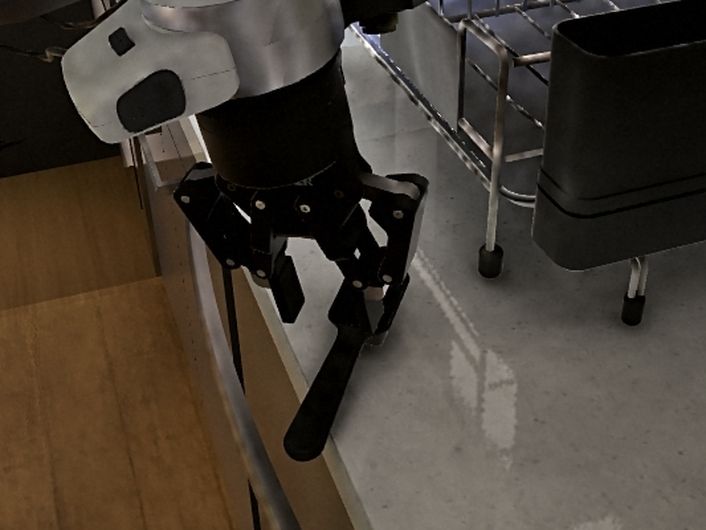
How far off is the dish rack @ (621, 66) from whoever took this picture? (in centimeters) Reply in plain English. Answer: The depth is 53.1 cm.
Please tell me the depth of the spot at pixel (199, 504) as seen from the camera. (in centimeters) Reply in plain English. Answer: I'd say 170.6 cm.
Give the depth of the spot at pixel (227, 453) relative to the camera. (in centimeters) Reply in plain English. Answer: Close to 145.2 cm.
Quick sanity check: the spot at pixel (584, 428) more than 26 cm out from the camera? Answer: Yes
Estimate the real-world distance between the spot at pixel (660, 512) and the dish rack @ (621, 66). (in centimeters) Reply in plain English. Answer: Just about 23.3 cm.
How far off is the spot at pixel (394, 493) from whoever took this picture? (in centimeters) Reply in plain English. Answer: Roughly 54.6 cm.
